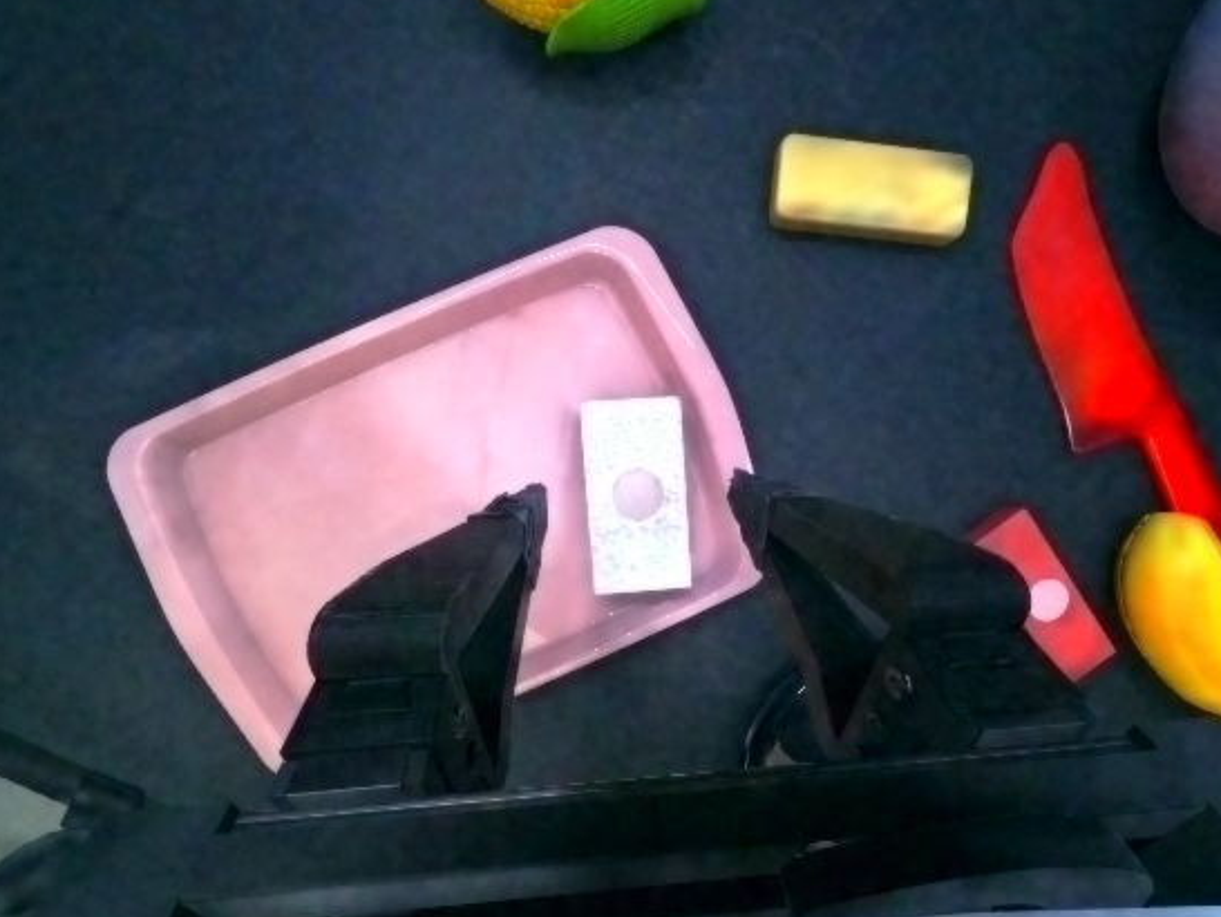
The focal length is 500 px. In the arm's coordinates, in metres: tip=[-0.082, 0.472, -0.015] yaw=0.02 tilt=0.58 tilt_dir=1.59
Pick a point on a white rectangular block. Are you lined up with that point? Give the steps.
White rectangular block: at (627, 459)
Going straight down, the gripper lands at: (630, 483)
Gap right in the image ≈ -0.001 m
Gap up in the image ≈ 0.009 m
Image right, in the arm's axes = (cos(yaw), sin(yaw)) = (cos(0.02), sin(0.02)) = (1.000, 0.020)
Image up, in the arm's axes = (-sin(yaw), cos(yaw)) = (-0.020, 1.000)
Move = gap right * image right + gap up * image up = -0.001 * (1.000, 0.020) + 0.009 * (-0.020, 1.000) = (-0.001, 0.009) m
Target = tip + move = (-0.082, 0.472) + (-0.001, 0.009) = (-0.083, 0.481) m
Length of the move = sqrt((-0.001)^2 + 0.009^2) = 0.009 m
Lined up (within 0.02 m)? 0.009 < 0.02, so yes
